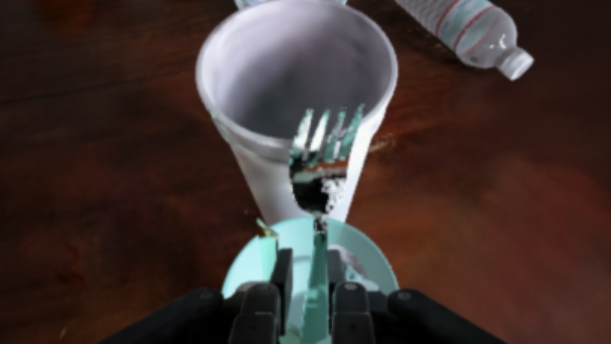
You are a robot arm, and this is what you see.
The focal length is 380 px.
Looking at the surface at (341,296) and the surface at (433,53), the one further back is the surface at (433,53).
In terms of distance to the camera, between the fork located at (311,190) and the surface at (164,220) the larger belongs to the surface at (164,220).
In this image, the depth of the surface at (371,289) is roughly 147 mm.
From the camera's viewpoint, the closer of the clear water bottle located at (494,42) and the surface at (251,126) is the surface at (251,126).
